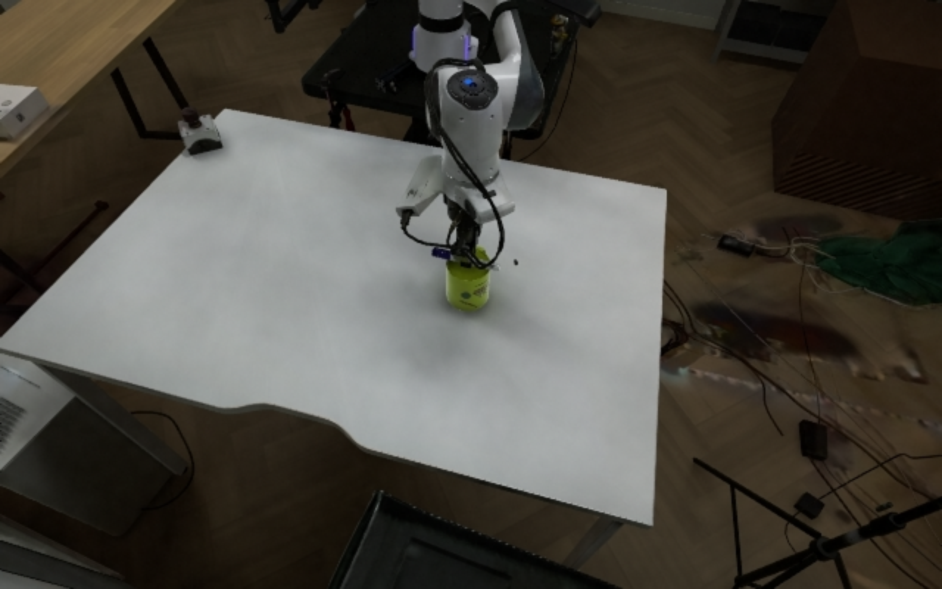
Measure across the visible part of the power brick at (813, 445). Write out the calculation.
Physical span ~ 11.4 cm
Edge pixels: (812, 422), (814, 459)
Span in pixels = sqrt((814 - 812)**2 + (459 - 422)**2) = 37 px
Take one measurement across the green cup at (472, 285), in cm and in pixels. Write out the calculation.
Physical span ~ 8.1 cm
Edge pixels: (446, 285), (488, 285)
Span in pixels = 488 - 446 = 42 px
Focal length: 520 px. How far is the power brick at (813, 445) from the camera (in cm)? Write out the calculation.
Depth = focal length * physical span / span in pixels = 520 * 11.4 / 37 = 160.2 cm
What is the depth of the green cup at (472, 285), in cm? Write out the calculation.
Depth = focal length * physical span / span in pixels = 520 * 8.1 / 42 = 100.3 cm
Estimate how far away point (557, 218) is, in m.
1.191
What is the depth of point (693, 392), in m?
1.727
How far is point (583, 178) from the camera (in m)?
1.280
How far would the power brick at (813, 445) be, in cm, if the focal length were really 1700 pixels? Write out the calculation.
Depth = focal length * physical span / span in pixels = 1700 * 11.4 / 37 = 523.8 cm
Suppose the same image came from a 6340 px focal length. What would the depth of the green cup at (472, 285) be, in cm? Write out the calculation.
Depth = focal length * physical span / span in pixels = 6340 * 8.1 / 42 = 1222.7 cm
